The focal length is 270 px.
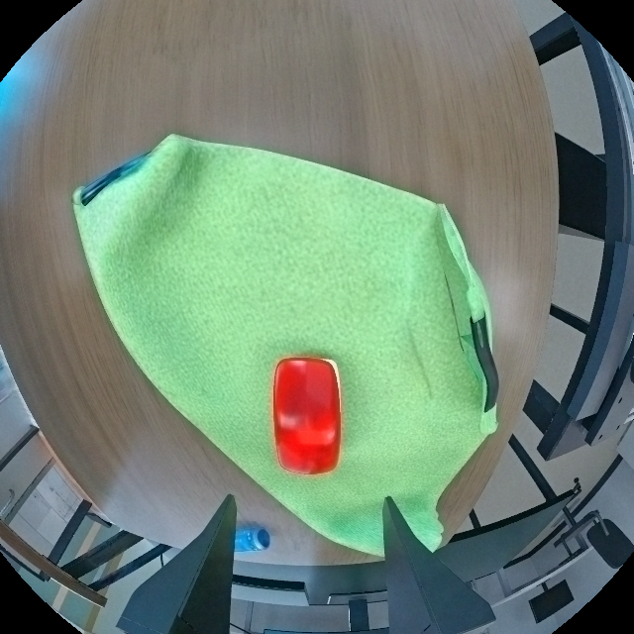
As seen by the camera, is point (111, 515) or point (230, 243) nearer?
point (230, 243)

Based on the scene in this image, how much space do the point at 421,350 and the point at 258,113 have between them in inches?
4.94

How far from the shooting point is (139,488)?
0.567ft

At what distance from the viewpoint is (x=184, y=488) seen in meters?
0.165

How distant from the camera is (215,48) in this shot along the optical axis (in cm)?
7.3

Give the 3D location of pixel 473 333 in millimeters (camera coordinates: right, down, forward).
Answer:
(58, 6, 89)

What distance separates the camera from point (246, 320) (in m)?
0.114

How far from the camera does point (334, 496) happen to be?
0.515 ft

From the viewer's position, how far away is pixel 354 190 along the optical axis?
95 millimetres

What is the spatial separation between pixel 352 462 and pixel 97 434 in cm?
19.4

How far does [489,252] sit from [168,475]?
0.250 m

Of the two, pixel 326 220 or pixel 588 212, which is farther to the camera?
pixel 588 212

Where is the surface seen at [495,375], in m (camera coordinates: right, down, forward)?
(0.074, 0.024, 0.094)

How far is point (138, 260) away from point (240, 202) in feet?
0.173

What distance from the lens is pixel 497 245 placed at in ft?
0.338

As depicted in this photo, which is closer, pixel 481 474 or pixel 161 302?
pixel 161 302

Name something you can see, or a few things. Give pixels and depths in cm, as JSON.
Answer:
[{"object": "blue cylinder", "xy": [258, 535], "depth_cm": 16.7}]

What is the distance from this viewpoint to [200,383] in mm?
126
